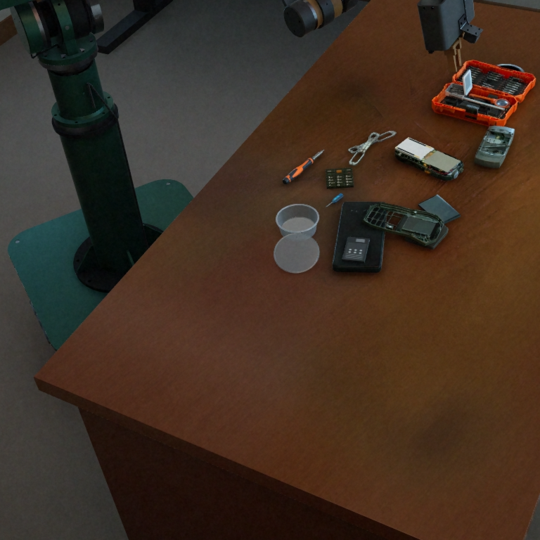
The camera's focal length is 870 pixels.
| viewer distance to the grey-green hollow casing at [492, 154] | 1.53 metres |
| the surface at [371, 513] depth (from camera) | 1.06 metres |
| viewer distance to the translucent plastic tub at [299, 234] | 1.40 metres |
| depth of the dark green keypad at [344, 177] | 1.53 metres |
